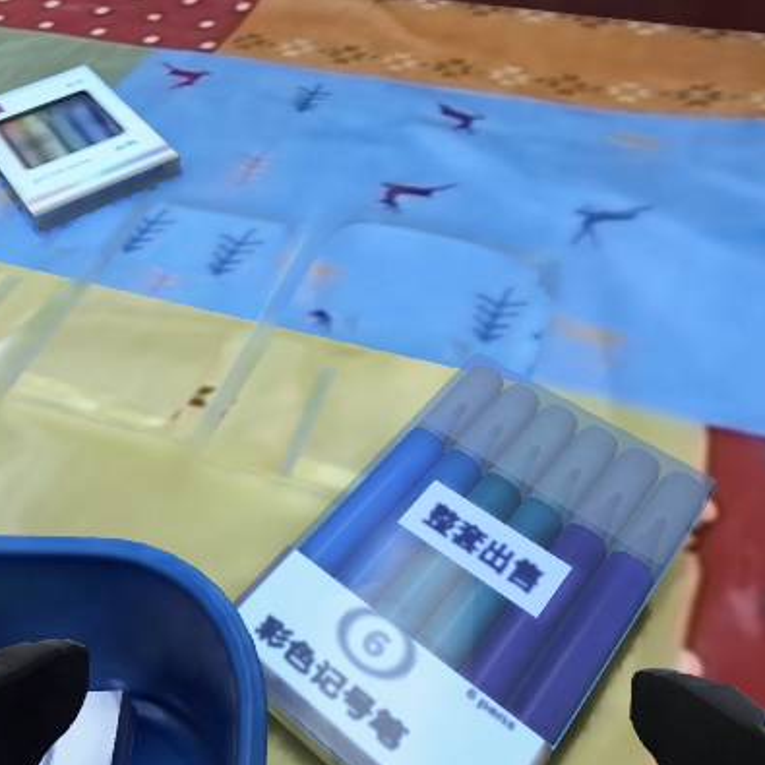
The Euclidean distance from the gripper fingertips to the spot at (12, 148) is 15.1 inches.
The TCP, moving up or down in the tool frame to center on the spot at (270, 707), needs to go 2.2 inches down.
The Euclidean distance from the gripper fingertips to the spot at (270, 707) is 4.8 inches.
